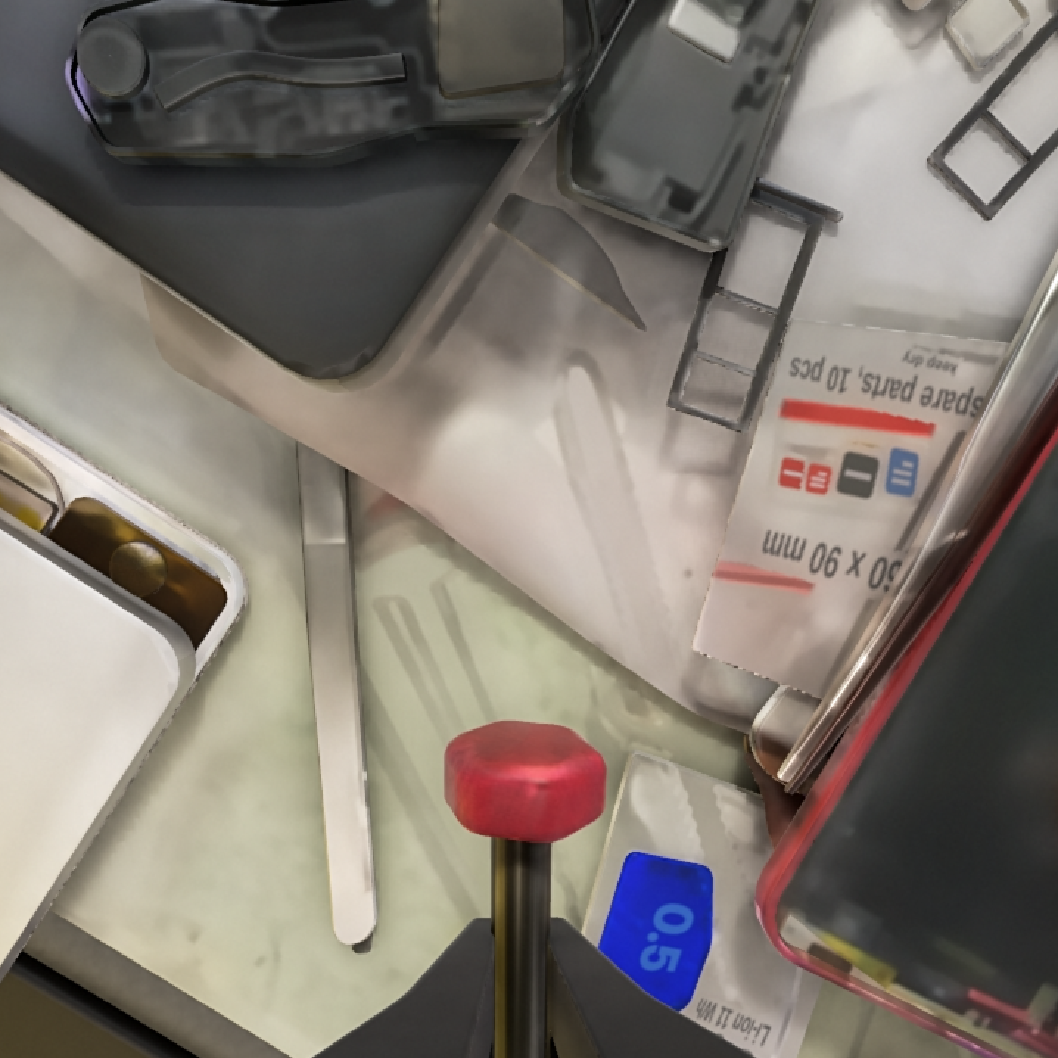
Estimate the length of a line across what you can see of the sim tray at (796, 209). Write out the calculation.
Physical size ≈ 1.5 cm
Opposite edges: (702, 286), (786, 323)
Apparent size = √((786 − 702)² + (323 − 286)²) = 92 px
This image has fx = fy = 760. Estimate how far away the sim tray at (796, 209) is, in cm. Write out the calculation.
Distance = focal length × physical size ÷ apparent size = 760 × 1.5 ÷ 92 = 12.4 cm
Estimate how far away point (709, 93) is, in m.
0.114
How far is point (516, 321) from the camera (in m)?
0.136
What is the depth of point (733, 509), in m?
0.132
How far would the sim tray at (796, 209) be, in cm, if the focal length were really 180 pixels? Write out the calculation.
Distance = focal length × physical size ÷ apparent size = 180 × 1.5 ÷ 92 = 2.9 cm
